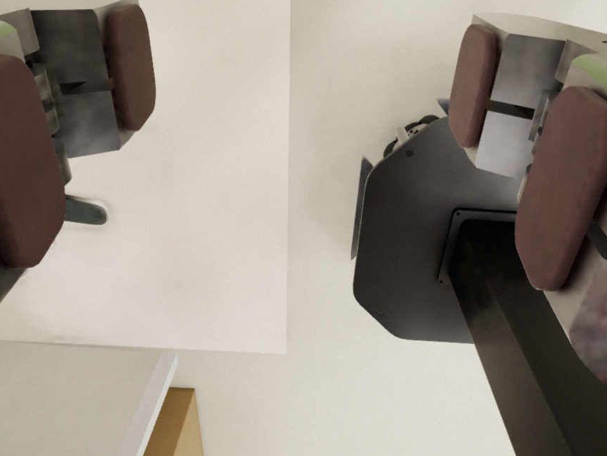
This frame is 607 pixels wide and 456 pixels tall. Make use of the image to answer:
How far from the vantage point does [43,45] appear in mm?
99

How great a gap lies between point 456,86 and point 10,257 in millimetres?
120

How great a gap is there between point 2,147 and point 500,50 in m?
0.10

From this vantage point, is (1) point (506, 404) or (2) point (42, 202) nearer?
(2) point (42, 202)

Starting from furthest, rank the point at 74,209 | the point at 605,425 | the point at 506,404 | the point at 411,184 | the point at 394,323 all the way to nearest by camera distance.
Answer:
1. the point at 74,209
2. the point at 394,323
3. the point at 411,184
4. the point at 506,404
5. the point at 605,425

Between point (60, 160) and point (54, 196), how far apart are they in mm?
26

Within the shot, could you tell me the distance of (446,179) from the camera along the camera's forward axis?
82.8cm

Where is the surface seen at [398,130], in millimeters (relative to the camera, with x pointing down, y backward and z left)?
(-192, -891, -189)

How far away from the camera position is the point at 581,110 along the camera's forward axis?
0.201 ft

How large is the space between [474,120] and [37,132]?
9.5 centimetres

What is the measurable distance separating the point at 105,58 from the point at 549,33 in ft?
0.34

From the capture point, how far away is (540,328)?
0.60 meters

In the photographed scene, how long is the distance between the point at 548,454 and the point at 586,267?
0.56 metres

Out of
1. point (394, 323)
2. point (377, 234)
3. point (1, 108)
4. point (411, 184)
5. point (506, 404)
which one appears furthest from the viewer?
point (394, 323)

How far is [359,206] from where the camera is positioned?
1000 mm

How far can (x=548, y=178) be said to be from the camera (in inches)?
2.77

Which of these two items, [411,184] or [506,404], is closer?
[506,404]

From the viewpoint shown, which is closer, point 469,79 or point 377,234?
point 469,79

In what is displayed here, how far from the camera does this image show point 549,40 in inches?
3.78

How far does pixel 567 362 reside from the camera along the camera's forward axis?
54.7cm

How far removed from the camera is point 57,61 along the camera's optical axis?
0.10 metres

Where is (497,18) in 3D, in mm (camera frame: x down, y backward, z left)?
(-58, -123, -54)

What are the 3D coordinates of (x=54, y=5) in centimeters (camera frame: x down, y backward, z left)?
(-5.0, -10.4, 5.5)
